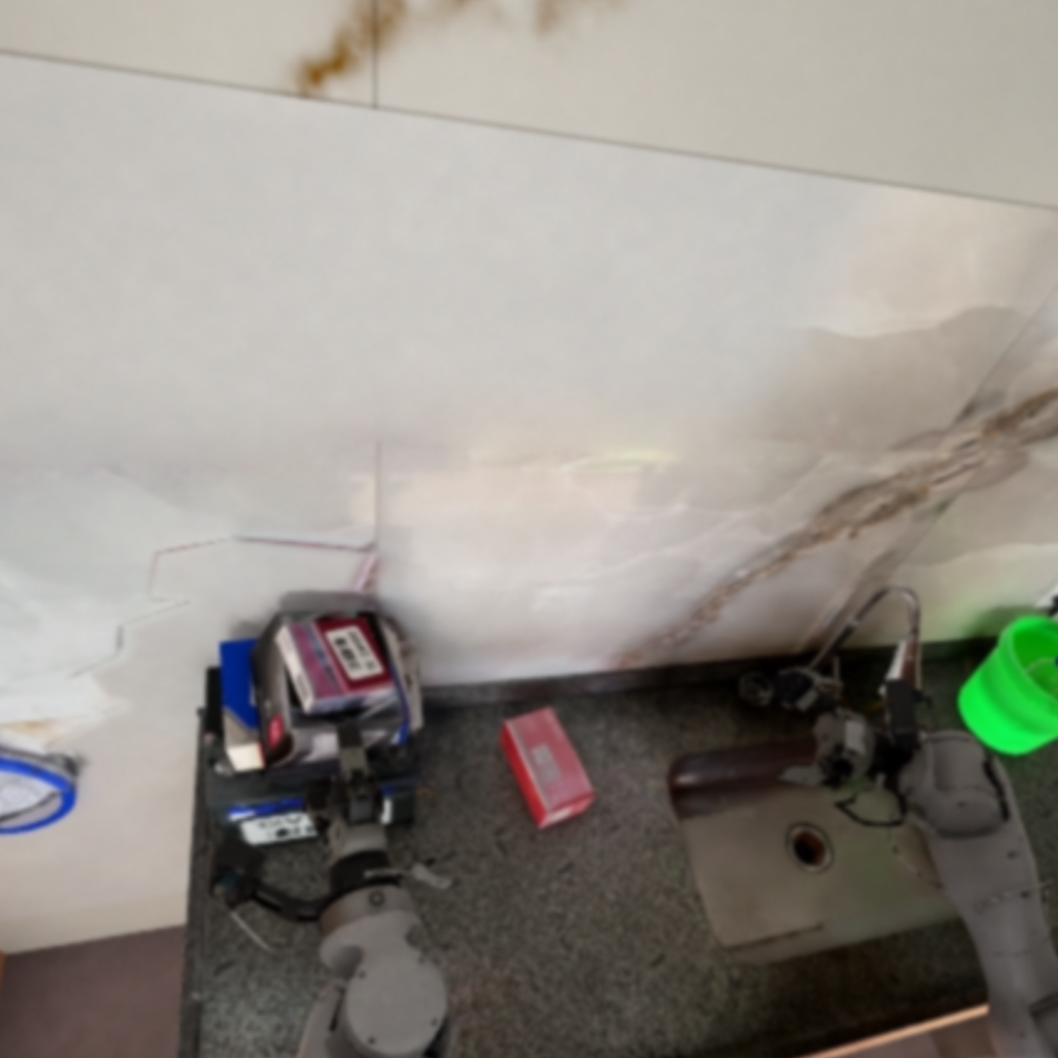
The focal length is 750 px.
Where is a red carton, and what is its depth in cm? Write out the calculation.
Position in the image: (545, 767)
Edge pixels: (524, 714), (569, 815)
Apparent size = √((569 − 524)² + (815 − 714)²) = 111 px
Real size ≈ 14.9 cm
Distance from the camera = focal length × real size / apparent size = 750 × 14.9 / 111 = 100.7 cm
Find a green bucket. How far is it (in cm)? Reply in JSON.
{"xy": [1001, 684], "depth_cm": 121.3}
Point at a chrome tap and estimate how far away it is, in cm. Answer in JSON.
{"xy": [904, 667], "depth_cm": 94.7}
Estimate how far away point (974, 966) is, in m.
1.031
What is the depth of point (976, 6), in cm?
51.2
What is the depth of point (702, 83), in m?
0.510
